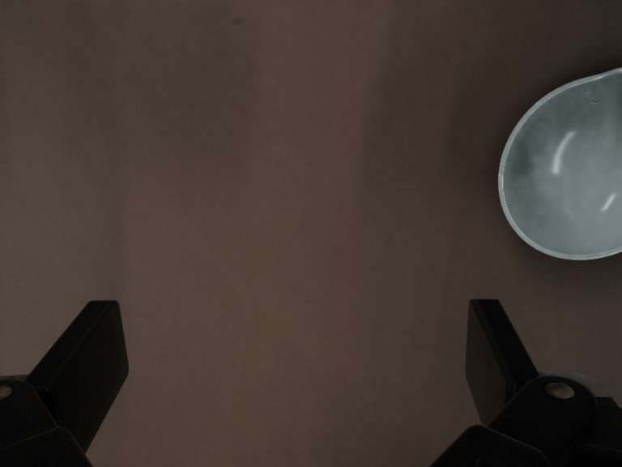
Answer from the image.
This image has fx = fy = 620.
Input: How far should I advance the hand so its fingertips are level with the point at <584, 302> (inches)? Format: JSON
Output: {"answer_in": 3.7}
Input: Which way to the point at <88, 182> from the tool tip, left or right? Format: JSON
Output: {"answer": "left"}
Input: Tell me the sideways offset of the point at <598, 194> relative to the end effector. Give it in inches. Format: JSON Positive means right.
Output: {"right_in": 4.4}
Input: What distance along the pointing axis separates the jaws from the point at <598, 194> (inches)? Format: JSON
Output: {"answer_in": 3.4}
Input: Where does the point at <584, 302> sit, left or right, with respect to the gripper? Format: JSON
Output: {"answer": "right"}
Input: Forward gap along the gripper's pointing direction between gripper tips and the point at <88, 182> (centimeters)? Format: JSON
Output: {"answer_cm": 8.7}
